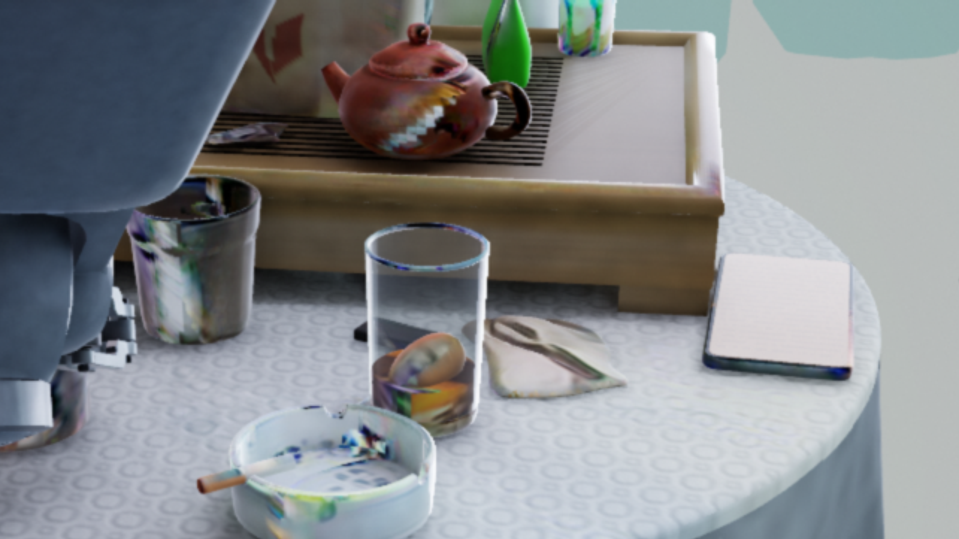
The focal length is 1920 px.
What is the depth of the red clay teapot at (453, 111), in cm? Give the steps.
True size ~ 10.6 cm
Endpoints: (339, 110), (531, 112)
Size in the image = sqrt((531 - 339)**2 + (112 - 110)**2) = 192 px
Depth = focal length * true size / size in the image = 1920 * 10.6 / 192 = 106.0 cm
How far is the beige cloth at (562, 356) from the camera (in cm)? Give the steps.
True size ~ 6.3 cm
Endpoints: (485, 356), (610, 356)
Size in the image = 610 - 485 = 125 px
Depth = focal length * true size / size in the image = 1920 * 6.3 / 125 = 96.8 cm
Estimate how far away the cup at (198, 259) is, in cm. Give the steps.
True size ~ 6.3 cm
Endpoints: (133, 255), (253, 263)
Size in the image = sqrt((253 - 133)**2 + (263 - 255)**2) = 120 px
Depth = focal length * true size / size in the image = 1920 * 6.3 / 120 = 100.8 cm
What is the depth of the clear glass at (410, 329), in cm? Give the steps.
True size ~ 5.4 cm
Endpoints: (367, 329), (483, 329)
Size in the image = 483 - 367 = 116 px
Depth = focal length * true size / size in the image = 1920 * 5.4 / 116 = 89.4 cm
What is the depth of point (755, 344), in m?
0.977
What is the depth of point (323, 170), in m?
1.061
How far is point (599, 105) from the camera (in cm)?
115.6
